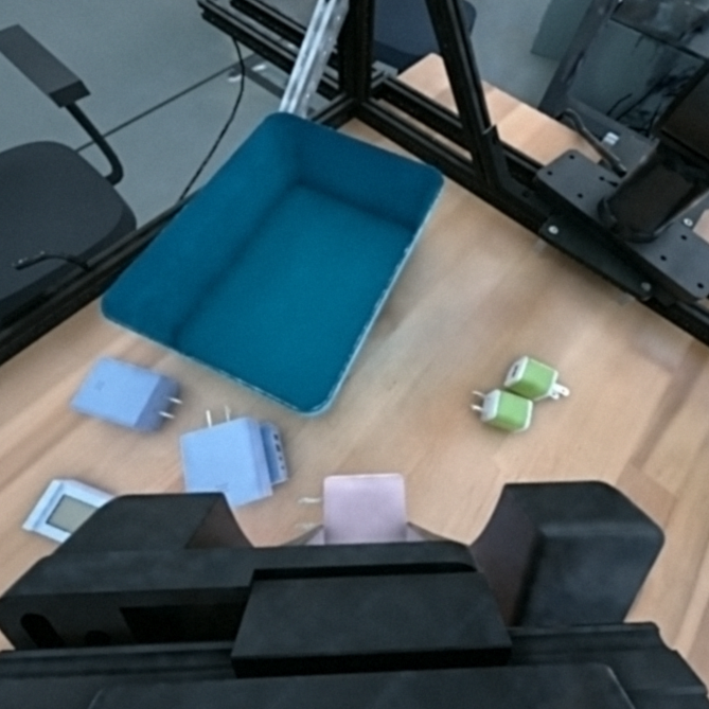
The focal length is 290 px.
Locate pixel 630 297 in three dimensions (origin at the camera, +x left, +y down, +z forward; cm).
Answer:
(-28.6, -5.7, 28.6)

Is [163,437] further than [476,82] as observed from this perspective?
No

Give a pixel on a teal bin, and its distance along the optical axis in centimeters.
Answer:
[272,300], 29.8 centimeters

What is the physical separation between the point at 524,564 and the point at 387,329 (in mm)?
252

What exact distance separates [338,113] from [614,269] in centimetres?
36.6

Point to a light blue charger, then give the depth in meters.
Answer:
(106,386), 0.237 meters

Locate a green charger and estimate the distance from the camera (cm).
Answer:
[533, 377], 24.0 cm

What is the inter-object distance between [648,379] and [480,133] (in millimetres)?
300

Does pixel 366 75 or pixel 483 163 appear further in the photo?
pixel 366 75

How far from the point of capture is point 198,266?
11.09 inches

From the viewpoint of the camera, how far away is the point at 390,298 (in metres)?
0.302

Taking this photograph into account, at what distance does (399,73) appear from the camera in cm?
136.3

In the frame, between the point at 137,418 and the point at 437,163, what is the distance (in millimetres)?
416

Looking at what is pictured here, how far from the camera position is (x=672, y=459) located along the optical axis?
23.8cm

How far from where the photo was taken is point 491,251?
0.325 metres

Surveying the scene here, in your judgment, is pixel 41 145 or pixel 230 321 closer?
pixel 230 321

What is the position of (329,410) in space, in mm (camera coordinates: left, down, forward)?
(21, 52, 258)

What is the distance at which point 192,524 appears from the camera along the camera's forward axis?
0.043m

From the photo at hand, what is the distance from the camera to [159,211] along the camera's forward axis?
4.787 feet

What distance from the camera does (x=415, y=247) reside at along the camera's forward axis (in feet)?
1.071
